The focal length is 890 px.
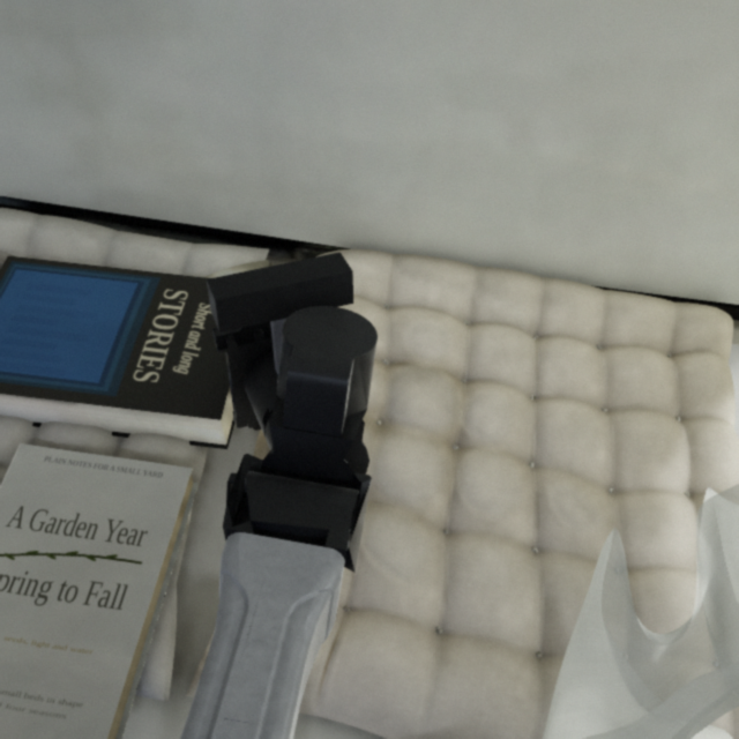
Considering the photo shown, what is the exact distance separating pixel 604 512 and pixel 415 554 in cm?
15.6

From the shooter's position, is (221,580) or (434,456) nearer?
(221,580)

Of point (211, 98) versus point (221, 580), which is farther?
point (211, 98)

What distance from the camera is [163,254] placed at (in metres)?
0.82

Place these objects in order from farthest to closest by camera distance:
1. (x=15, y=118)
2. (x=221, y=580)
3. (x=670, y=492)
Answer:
(x=15, y=118), (x=670, y=492), (x=221, y=580)

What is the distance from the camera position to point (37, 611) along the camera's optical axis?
0.60m

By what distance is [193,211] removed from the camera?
2.737ft

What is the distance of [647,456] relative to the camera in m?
0.73

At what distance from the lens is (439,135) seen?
28.67 inches

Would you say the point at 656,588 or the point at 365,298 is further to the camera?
the point at 365,298

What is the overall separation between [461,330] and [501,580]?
23.3 centimetres

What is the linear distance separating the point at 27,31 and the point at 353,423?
425 millimetres

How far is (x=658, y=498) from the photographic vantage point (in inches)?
27.95

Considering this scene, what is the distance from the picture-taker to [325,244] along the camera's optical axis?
0.85m

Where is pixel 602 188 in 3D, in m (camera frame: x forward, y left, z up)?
(0.752, -0.197, 0.153)

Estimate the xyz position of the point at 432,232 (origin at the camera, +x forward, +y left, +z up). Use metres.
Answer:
(0.818, -0.058, 0.126)

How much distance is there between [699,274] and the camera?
0.82 metres

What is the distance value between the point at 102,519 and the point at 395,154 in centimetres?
37.6

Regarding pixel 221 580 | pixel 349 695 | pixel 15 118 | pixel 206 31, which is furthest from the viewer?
pixel 15 118

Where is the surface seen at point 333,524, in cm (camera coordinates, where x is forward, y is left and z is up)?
(49.7, 2.0, -8.7)

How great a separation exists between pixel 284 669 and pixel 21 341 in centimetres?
40.8

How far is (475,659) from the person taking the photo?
632 mm

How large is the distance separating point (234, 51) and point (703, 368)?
47.8 cm
